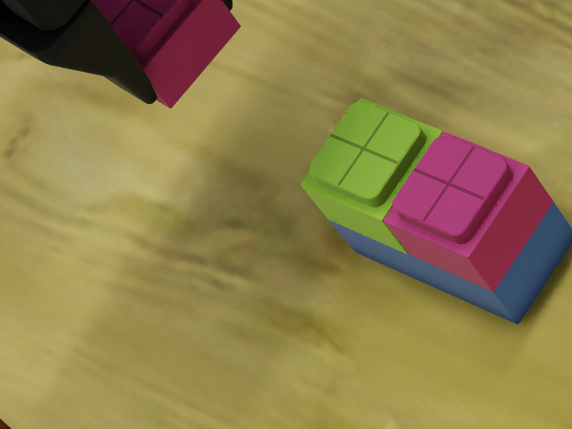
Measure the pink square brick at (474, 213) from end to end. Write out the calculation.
Actual span ~ 3.8 cm
Edges: (412, 172), (523, 246)
Span in pixels = sqrt((523 - 412)**2 + (246 - 172)**2) = 133 px
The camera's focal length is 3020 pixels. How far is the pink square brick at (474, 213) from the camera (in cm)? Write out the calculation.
Depth = focal length * actual span / span in pixels = 3020 * 3.8 / 133 = 86.3 cm
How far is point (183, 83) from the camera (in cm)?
86.0
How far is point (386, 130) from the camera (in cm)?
85.7
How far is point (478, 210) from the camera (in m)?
0.830
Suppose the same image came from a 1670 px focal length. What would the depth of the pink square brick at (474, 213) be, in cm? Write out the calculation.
Depth = focal length * actual span / span in pixels = 1670 * 3.8 / 133 = 47.7 cm
